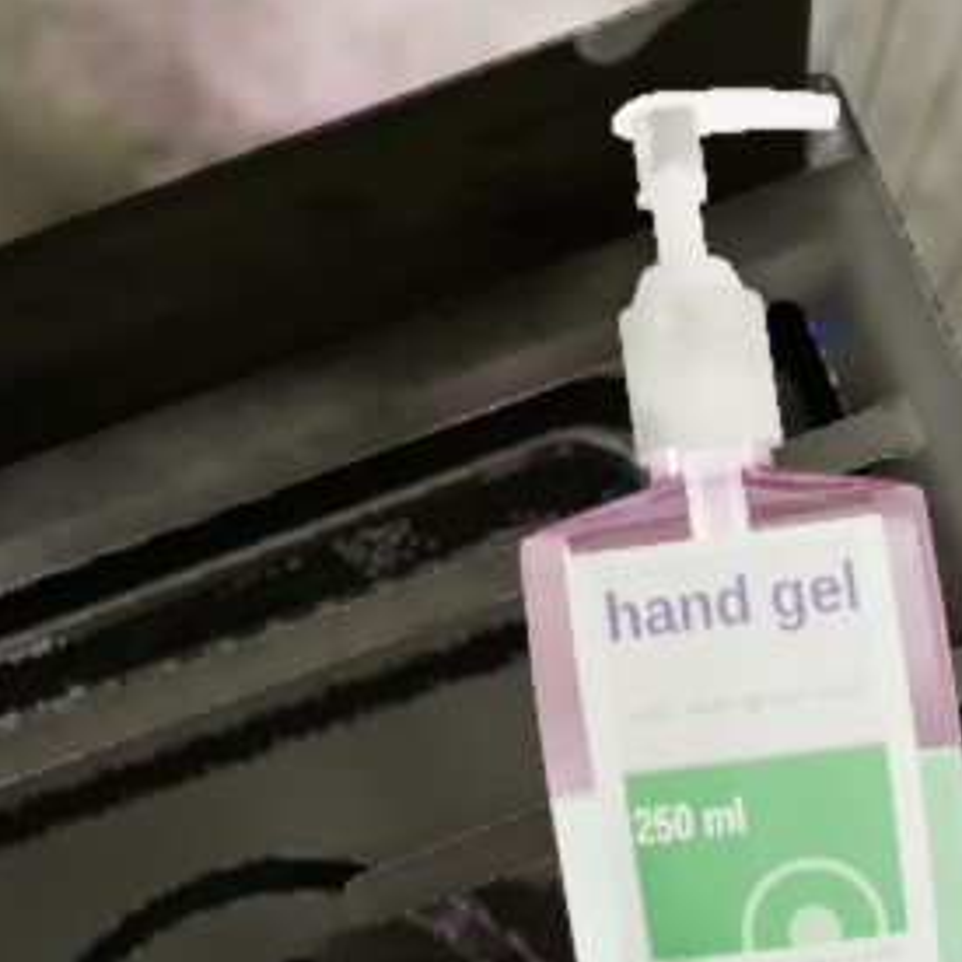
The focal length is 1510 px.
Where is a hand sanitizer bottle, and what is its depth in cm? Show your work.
Position in the image: (725, 718)
Edges: (549, 800), (961, 741)
Span in the image = √((961 - 549)² + (800 - 741)²) = 416 px
Actual span ≈ 7.1 cm
Depth = focal length · actual span / span in the image = 1510 · 7.1 / 416 = 25.8 cm
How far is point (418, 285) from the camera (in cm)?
33.4
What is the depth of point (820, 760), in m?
0.25
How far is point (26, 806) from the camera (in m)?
0.36
